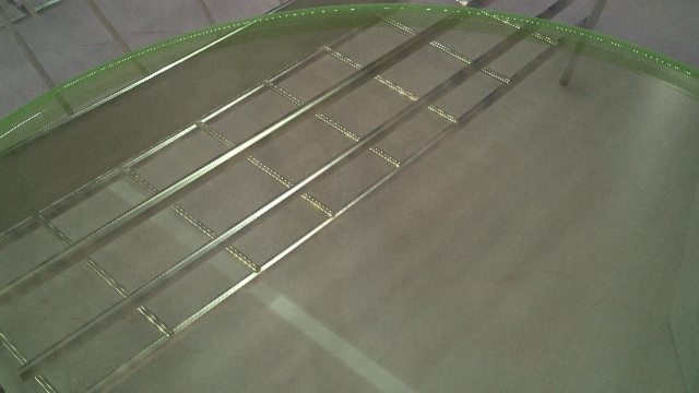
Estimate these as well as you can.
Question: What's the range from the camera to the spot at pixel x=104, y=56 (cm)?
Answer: 35.3 cm

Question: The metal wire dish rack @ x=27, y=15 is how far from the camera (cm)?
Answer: 31.9 cm

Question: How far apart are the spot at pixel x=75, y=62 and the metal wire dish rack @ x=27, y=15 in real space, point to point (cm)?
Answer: 3.5 cm

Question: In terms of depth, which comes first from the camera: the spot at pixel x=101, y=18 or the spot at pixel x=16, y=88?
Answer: The spot at pixel x=101, y=18

